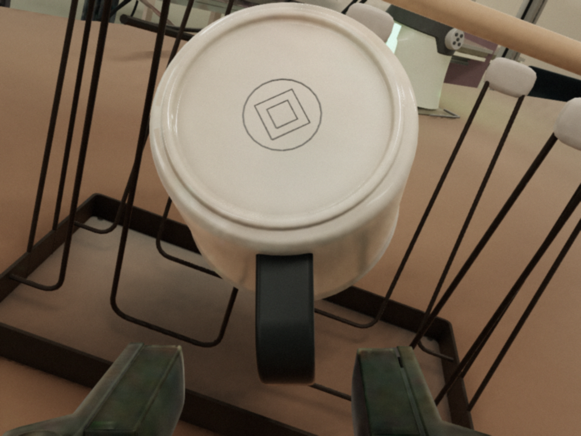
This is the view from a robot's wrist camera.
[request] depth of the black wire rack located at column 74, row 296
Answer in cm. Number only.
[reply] 29
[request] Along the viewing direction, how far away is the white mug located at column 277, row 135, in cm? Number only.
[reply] 18
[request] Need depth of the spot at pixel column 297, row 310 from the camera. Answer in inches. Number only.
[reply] 7
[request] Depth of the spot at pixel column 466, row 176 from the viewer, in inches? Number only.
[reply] 27
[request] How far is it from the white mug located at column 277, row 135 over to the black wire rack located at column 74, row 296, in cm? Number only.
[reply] 16
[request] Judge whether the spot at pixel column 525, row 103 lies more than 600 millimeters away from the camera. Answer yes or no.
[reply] yes
